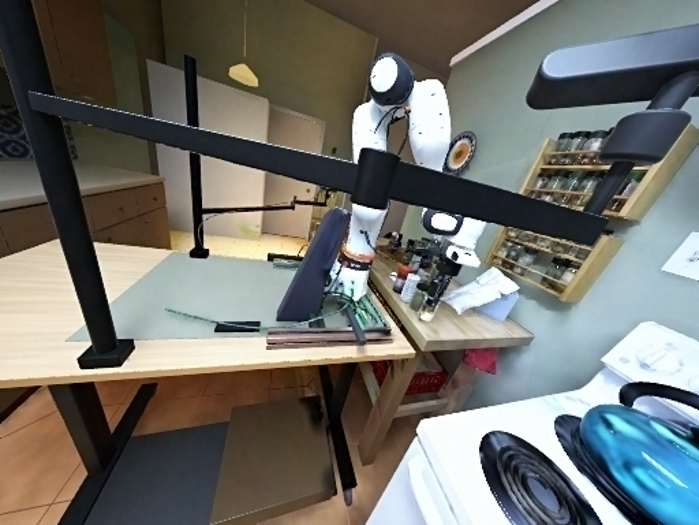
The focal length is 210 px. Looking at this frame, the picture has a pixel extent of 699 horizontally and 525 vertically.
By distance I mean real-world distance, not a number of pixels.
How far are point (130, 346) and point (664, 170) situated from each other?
1.372 m

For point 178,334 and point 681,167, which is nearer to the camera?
point 178,334

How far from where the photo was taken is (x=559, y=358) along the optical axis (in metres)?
0.760

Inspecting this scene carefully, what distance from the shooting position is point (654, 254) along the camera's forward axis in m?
0.587

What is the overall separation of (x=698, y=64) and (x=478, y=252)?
108.2 centimetres

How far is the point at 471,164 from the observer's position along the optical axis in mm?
1201

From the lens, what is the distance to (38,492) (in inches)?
30.38

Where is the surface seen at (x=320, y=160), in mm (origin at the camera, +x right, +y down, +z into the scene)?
(-20, -70, 142)

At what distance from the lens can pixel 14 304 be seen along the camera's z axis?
0.483 meters

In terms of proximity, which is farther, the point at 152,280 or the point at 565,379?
the point at 565,379

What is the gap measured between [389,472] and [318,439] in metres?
0.438

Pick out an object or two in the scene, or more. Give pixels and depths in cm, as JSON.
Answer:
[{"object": "wooden spice shelf", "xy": [576, 289], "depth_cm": 67.8}, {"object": "red crate", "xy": [412, 390], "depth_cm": 110.4}, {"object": "tall black panel", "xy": [321, 263], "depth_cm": 59.1}, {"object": "large white cloth", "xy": [464, 300], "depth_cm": 82.1}, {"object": "blue kettle", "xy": [630, 458], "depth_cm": 35.4}, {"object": "hanging red pot holder", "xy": [481, 356], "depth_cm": 77.0}]

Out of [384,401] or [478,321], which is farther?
[384,401]

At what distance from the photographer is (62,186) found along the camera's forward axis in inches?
11.45

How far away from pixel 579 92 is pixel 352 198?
207mm

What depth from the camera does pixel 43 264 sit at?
623 millimetres

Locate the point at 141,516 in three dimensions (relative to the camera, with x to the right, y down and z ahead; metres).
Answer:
(-0.739, 0.898, 0.731)

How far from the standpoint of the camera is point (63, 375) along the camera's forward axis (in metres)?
0.379
